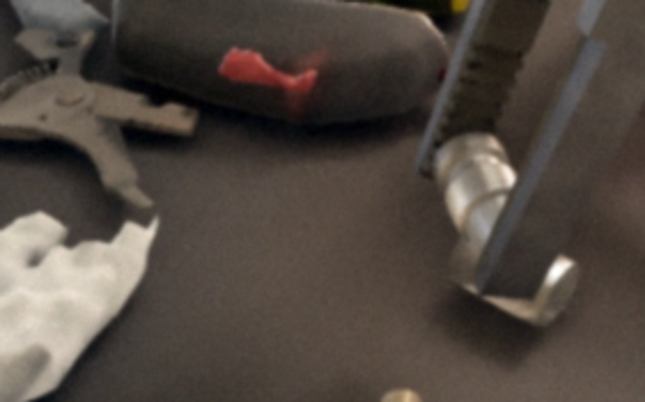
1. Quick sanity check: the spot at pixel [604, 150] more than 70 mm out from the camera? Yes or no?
yes
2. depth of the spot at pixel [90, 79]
324 mm
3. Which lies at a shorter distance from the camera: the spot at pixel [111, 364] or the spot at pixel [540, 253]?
the spot at pixel [540, 253]
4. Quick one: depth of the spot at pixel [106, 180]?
265 mm
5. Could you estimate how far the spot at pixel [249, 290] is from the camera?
241 mm
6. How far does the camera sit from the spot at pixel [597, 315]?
224 mm
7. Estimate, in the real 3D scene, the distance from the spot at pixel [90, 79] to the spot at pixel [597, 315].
193 mm
